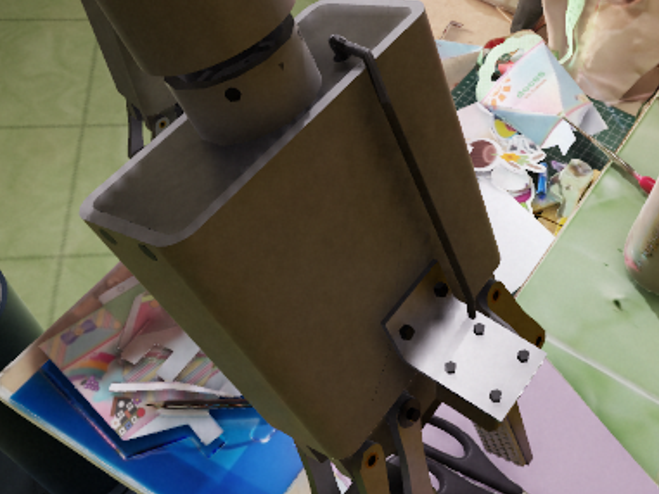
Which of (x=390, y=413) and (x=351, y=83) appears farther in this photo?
(x=390, y=413)

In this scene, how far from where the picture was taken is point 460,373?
222 millimetres

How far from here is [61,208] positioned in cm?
215.8

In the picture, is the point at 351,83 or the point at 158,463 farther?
the point at 158,463

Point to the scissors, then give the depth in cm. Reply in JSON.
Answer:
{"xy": [454, 484], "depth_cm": 36.9}

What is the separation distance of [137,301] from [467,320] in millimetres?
518

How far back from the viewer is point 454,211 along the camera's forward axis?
0.763 ft

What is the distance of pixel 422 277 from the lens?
0.736 feet

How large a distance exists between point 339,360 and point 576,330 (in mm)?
269

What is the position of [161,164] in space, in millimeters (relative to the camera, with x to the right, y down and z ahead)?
(-40, -19, 198)

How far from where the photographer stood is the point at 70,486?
134.2cm

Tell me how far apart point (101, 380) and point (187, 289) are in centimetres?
51.4

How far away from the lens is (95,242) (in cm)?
208.6

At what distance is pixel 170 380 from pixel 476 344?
47.0cm

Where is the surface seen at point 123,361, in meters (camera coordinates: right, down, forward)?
(-0.171, 0.099, 0.672)

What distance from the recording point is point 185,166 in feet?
0.63

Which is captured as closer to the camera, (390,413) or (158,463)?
(390,413)

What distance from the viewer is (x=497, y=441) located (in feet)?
1.05
